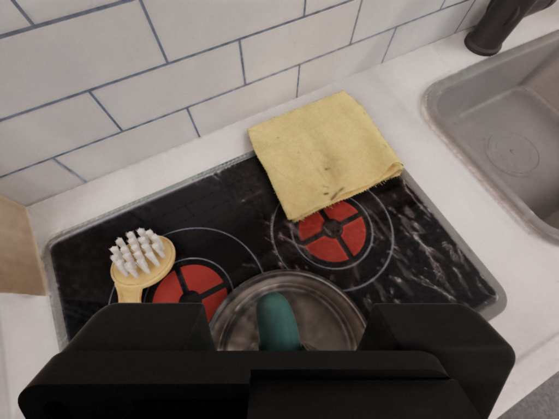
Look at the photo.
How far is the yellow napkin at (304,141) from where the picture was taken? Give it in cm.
approximately 21.8 centimeters
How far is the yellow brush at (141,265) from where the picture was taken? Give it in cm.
approximately 15.8 centimeters
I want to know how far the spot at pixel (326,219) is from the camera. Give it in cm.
approximately 20.1 centimeters
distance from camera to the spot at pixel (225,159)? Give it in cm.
approximately 22.6 centimeters
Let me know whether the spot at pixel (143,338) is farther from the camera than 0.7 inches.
yes
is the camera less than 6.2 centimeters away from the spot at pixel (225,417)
yes
